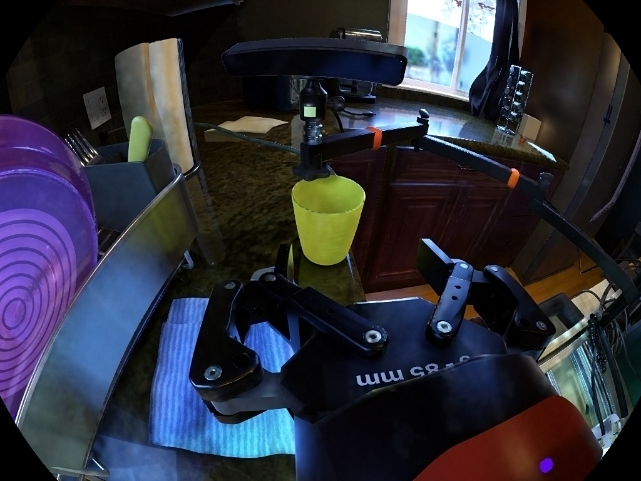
(1) From this vantage point, how far off is the dish rack seen at x=159, y=252, in centimeters?
Solution: In this image, the depth of the dish rack seen at x=159, y=252 is roughly 18.7 cm.
(2) Which lies at a shorter distance from the camera: the spice rack seen at x=526, y=74 or the yellow cup seen at x=318, y=210?
Solution: Of the yellow cup seen at x=318, y=210 and the spice rack seen at x=526, y=74, the one nearer the lens is the yellow cup.
(3) Need to know if the green utensil seen at x=139, y=137 is further from the camera than the cream napkin seen at x=263, y=124.
Solution: no
(4) How far is the paper towel stand seen at x=183, y=78 from me, looking through this camera, in centimeters?
Solution: Relative to the camera, the paper towel stand seen at x=183, y=78 sits at a depth of 34.8 cm.
(5) Find the distance between pixel x=166, y=232 and the camera. Measure in centimeters.
Solution: Measured from the camera, pixel x=166, y=232 is 19.4 cm away.
